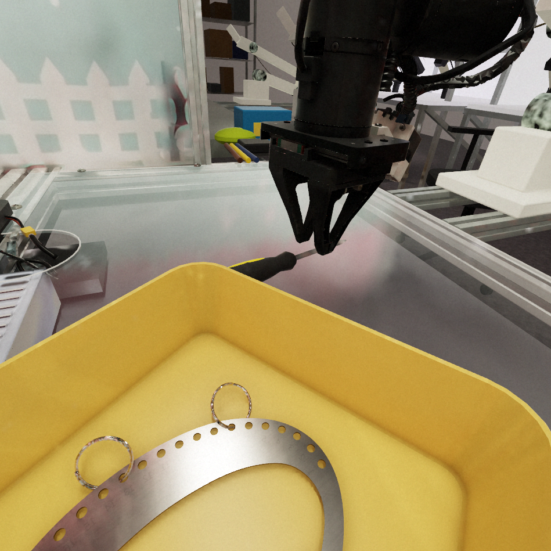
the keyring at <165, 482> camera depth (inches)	5.3
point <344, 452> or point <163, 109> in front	point <344, 452>
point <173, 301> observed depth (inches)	7.4
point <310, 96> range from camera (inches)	7.8
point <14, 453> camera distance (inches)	5.2
